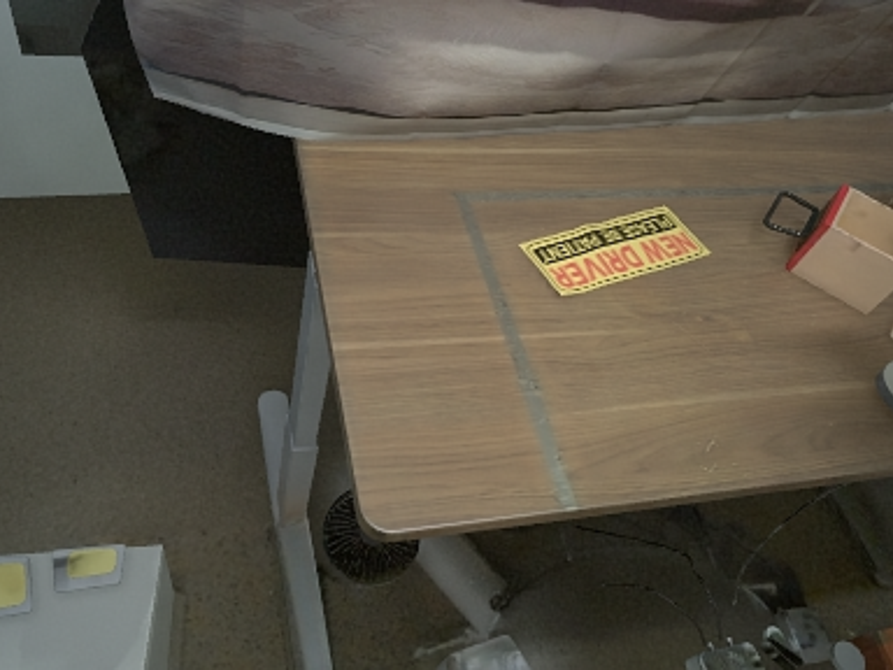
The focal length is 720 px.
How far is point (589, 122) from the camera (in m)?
1.114
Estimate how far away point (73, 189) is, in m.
2.034
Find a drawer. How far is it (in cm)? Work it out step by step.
Location: (838, 240)
Endpoints: (815, 285), (866, 195)
Size in pixels = √((866 - 815)² + (285 - 195)²) = 103 px
Real size ≈ 14.5 cm
Depth = focal length × real size / size in pixels = 720 × 14.5 / 103 = 101.4 cm
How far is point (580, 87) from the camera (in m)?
1.012
